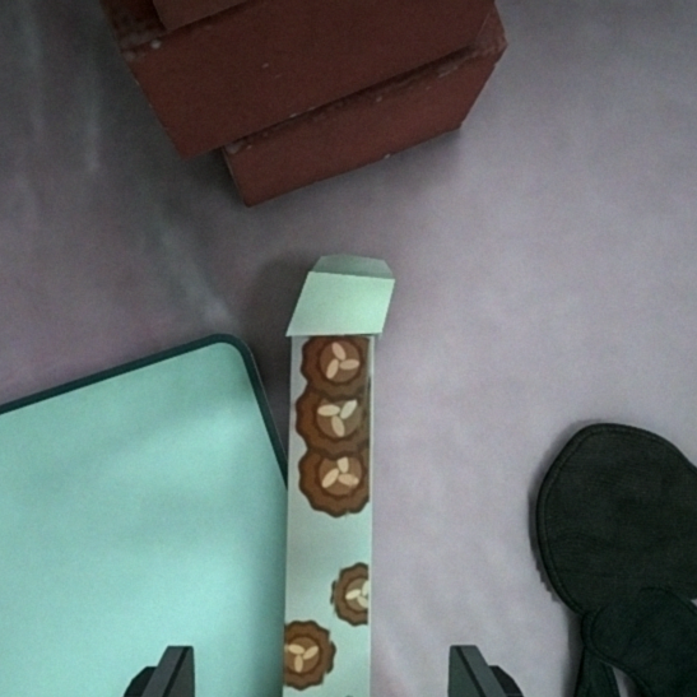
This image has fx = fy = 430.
**Question:** I need to line up with the red brick @ (394, 122). How far sideways?
**Answer:** Probably 1.3 in to the right.

**Question:** I need to line up with the point at (249, 582). How far sideways?
**Answer:** Probably 1.4 in to the left.

**Question:** I need to line up with the point at (347, 77). How far sideways?
**Answer:** Probably 0.4 in to the right.

**Question:** I need to line up with the point at (599, 506). How far sideways?
**Answer:** Probably 5.5 in to the right.

**Question:** In camera terms, does the TCP go up or down to point at the red brick @ (394, 122)?
**Answer:** Looks like up.

**Question:** What's the approach-axis offset to the red brick @ (394, 122) from the fingertips?
**Answer:** About 2.9 in along the axis.

